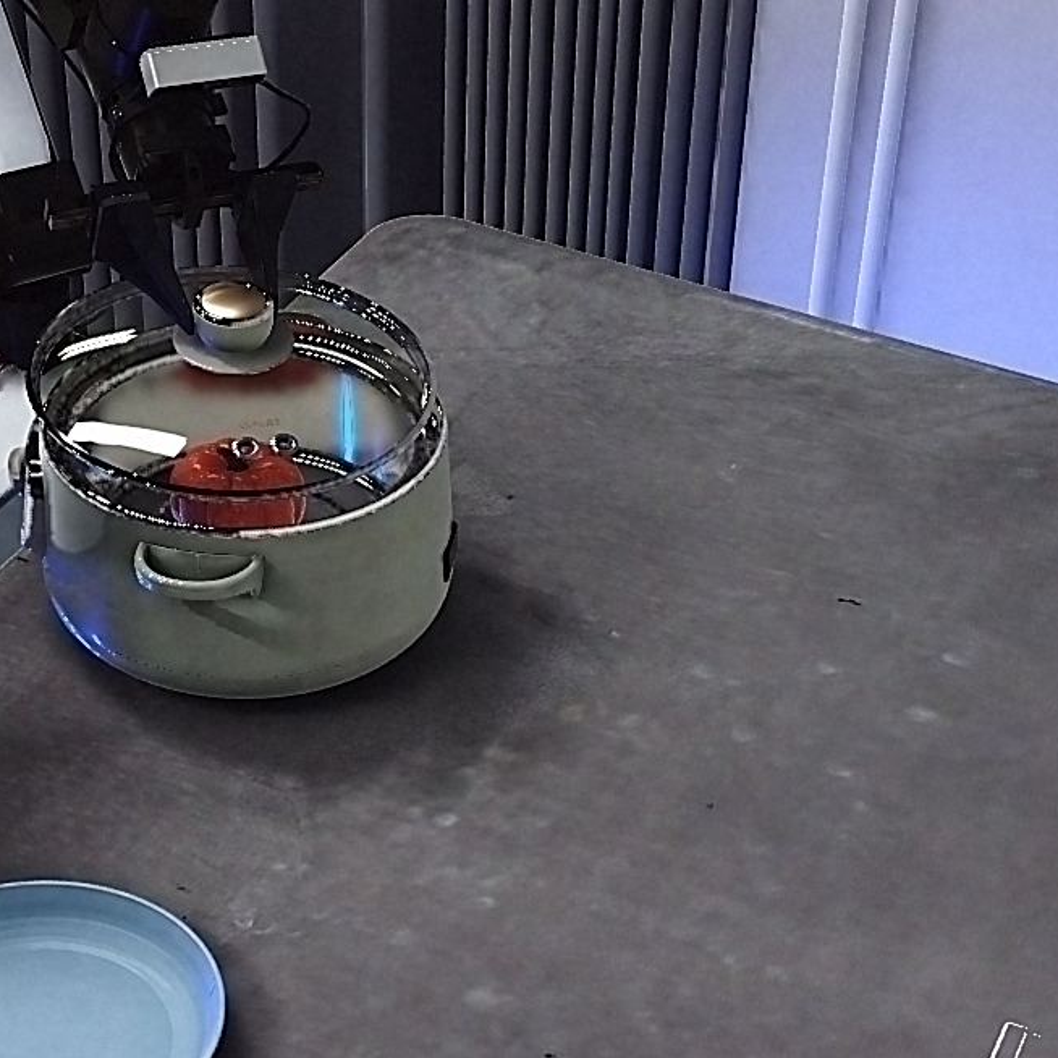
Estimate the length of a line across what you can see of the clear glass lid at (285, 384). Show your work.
Physical size ≈ 23.6 cm
Edge pixels: (26, 384), (436, 384)
Apparent size = 436 - 26 = 410 px
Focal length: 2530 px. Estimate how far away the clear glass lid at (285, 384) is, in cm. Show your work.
Distance = focal length · physical size / apparent size = 2530 · 23.6 / 410 = 145.6 cm
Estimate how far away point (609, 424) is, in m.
1.78
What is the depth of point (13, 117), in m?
1.68
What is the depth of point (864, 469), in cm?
176.7
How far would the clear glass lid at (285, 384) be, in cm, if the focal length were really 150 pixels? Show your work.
Distance = focal length · physical size / apparent size = 150 · 23.6 / 410 = 8.6 cm
